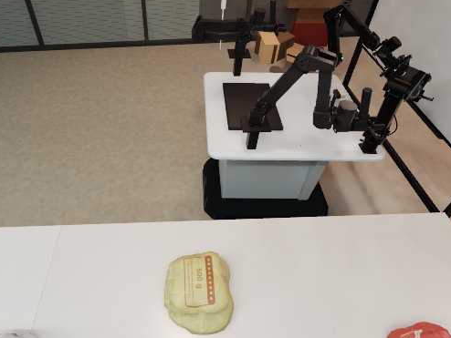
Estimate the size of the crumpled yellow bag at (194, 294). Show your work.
True span ≈ 19.4 cm
Opposite edges: (164, 298), (229, 290)
Apparent span = √((229 - 164)² + (298 - 290)²) = 65 px
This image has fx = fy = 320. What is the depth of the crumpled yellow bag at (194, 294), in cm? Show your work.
Distance = focal length · true span / apparent span = 320 · 19.4 / 65 = 95.5 cm
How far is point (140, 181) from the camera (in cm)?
221.6
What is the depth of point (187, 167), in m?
2.320
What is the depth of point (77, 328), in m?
0.898
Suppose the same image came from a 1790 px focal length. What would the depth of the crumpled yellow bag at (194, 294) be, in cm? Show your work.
Distance = focal length · true span / apparent span = 1790 · 19.4 / 65 = 534.2 cm
